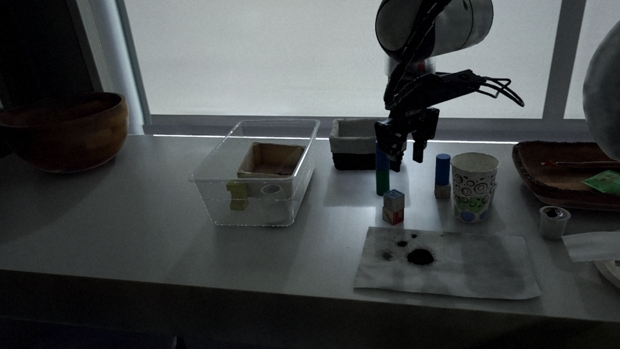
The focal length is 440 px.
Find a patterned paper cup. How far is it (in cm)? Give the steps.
Location: (477, 185)
Endpoints: (475, 152), (475, 222)
Size in pixels = 222 - 152 = 70 px
Physical size: about 13.4 cm
Distance = focal length * physical size / size in pixels = 440 * 13.4 / 70 = 84.2 cm
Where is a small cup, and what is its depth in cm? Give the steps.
Location: (557, 223)
Endpoints: (555, 206), (555, 239)
Size in pixels = 239 - 206 = 33 px
Physical size: about 6.0 cm
Distance = focal length * physical size / size in pixels = 440 * 6.0 / 33 = 80.0 cm
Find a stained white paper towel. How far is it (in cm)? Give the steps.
Location: (466, 257)
Endpoints: (360, 257), (531, 269)
Size in pixels = sqrt((531 - 360)^2 + (269 - 257)^2) = 171 px
Physical size: about 27.4 cm
Distance = focal length * physical size / size in pixels = 440 * 27.4 / 171 = 70.5 cm
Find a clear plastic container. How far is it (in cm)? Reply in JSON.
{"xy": [229, 195], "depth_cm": 82.3}
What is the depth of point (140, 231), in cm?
87.1
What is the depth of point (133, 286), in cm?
74.0
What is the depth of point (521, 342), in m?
0.650
